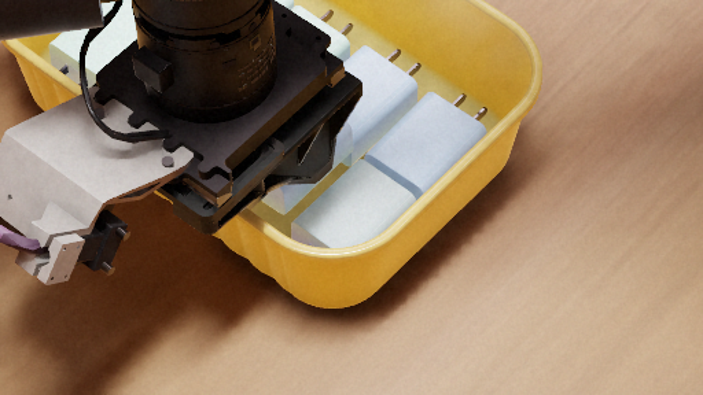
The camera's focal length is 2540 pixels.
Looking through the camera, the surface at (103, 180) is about one thousand thirty-three millimetres away.
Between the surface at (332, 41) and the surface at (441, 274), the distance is one hundred thirty millimetres.
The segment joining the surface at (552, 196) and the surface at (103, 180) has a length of two hundred fifty-five millimetres.
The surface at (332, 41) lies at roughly one thousand two hundred seventeen millimetres from the camera.
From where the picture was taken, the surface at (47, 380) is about one thousand one hundred thirty-eight millimetres away.
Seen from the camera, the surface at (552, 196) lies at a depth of one thousand one hundred ninety-six millimetres.
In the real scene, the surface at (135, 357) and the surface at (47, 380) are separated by forty-one millimetres, point to point.
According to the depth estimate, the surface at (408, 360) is one thousand one hundred forty-four millimetres from the camera.
